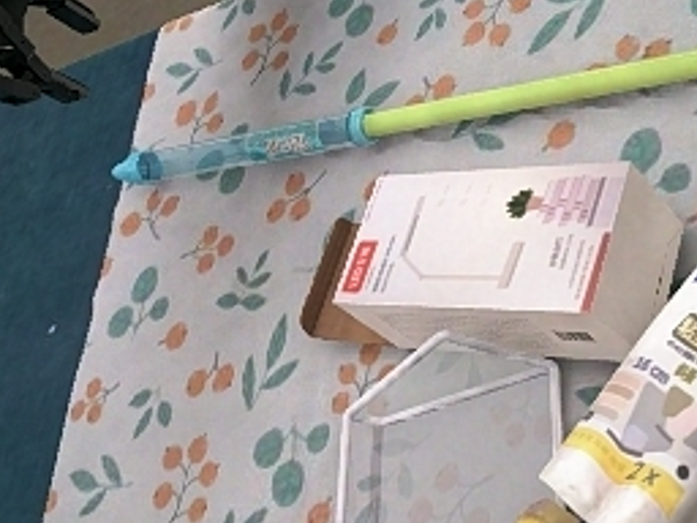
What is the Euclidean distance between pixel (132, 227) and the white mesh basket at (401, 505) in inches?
18.4
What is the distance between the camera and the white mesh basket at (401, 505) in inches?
33.3
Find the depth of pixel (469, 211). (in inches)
32.4
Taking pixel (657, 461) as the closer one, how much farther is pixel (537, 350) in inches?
5.2
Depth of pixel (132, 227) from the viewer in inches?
47.1
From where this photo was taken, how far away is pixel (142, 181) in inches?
46.5
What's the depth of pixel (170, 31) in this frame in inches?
52.1
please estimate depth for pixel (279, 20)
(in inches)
47.8
